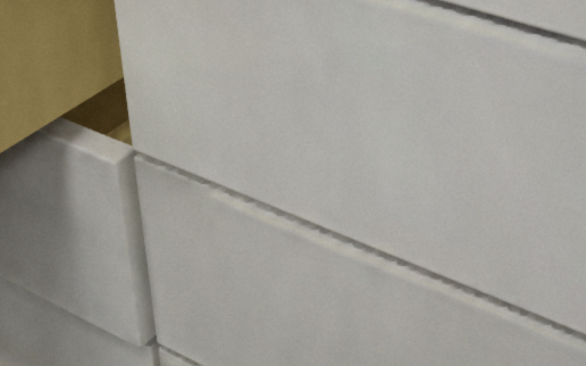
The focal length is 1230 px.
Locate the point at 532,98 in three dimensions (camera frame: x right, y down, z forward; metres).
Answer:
(0.098, -0.035, 0.501)

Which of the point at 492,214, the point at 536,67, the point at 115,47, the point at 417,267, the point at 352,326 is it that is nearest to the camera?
the point at 536,67

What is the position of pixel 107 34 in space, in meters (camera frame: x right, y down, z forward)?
(-0.104, -0.083, 0.690)

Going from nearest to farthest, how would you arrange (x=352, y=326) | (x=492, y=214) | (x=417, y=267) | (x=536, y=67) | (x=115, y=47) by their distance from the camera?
(x=536, y=67) < (x=492, y=214) < (x=417, y=267) < (x=352, y=326) < (x=115, y=47)

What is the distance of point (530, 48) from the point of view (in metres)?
0.489

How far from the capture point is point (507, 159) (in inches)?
20.64

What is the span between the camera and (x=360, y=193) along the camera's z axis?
0.589 meters

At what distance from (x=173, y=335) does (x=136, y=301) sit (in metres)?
0.031

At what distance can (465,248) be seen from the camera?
1.853 ft

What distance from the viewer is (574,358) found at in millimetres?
557

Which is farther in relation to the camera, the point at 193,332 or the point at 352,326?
the point at 193,332

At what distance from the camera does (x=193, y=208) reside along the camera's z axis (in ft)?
2.212

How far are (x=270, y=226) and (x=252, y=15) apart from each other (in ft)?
0.400

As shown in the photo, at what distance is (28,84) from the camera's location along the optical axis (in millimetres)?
652

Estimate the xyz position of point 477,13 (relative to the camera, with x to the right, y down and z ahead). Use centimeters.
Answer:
(7.6, -7.0, 50.3)

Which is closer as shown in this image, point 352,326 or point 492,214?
point 492,214

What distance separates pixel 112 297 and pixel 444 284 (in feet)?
0.807

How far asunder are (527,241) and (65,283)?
34.4 centimetres

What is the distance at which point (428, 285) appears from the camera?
0.591 meters

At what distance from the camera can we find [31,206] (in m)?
0.755

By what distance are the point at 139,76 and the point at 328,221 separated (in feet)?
0.423

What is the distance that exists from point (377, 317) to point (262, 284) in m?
0.076

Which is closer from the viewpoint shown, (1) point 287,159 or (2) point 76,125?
(1) point 287,159
